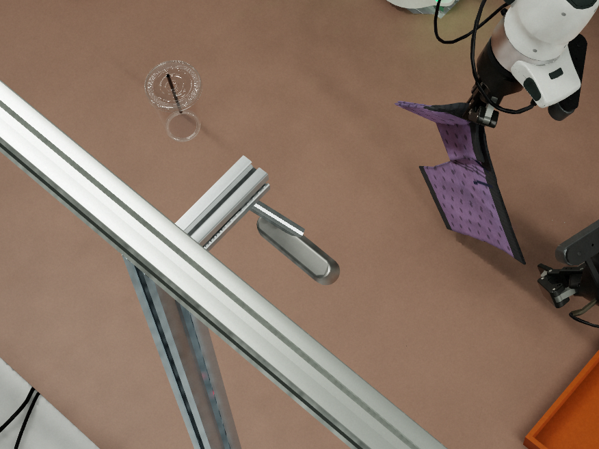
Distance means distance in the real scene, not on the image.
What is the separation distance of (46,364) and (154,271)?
1.279 metres

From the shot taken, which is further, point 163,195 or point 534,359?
point 163,195

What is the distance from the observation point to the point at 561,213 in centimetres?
247.4

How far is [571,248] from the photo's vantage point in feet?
6.152

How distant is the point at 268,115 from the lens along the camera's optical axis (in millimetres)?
2589

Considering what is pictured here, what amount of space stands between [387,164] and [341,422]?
146.7 centimetres

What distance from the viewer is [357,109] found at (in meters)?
2.586

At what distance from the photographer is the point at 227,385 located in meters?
2.365

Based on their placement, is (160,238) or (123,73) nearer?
(160,238)

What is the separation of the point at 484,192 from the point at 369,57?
0.552 meters

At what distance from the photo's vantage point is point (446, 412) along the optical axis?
7.631ft

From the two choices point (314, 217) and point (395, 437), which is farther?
point (314, 217)

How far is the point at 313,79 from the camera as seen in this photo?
2618 mm

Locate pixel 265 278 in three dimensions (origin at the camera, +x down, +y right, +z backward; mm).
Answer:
(91, -57, -2447)

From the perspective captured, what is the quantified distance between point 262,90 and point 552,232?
1.901 feet

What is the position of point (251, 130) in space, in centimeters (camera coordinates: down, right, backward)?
(-16.7, -8.4, -257.7)

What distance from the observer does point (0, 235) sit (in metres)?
2.508
